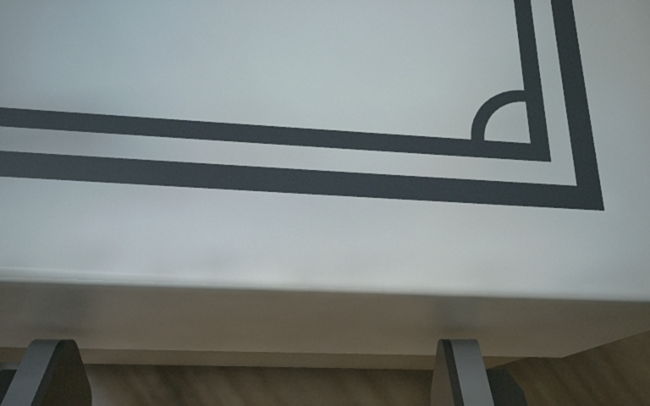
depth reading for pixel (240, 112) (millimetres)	109
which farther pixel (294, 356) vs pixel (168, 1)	pixel (294, 356)
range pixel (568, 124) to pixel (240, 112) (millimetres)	55
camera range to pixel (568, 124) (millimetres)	116
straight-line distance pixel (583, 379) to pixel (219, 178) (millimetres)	166
